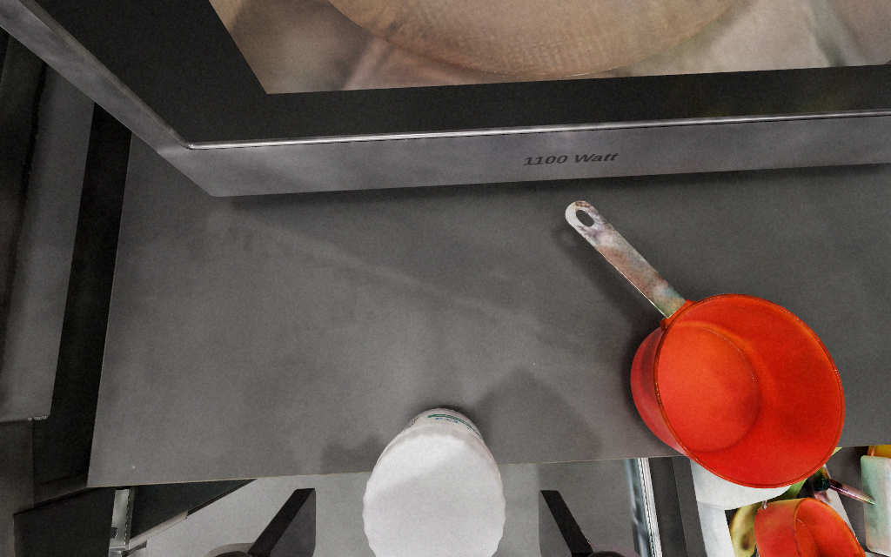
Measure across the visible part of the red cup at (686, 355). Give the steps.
Actual size ≈ 8.2 cm
Endpoints: (648, 426), (719, 294)
Size in pixels = sqrt((719 - 648)^2 + (426 - 294)^2) = 150 px
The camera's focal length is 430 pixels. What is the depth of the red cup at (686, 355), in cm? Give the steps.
Depth = focal length * actual size / size in pixels = 430 * 8.2 / 150 = 23.5 cm
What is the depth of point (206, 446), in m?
0.259
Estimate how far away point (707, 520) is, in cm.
35.0
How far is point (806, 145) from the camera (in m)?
0.248
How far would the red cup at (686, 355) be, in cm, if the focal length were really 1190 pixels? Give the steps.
Depth = focal length * actual size / size in pixels = 1190 * 8.2 / 150 = 65.1 cm
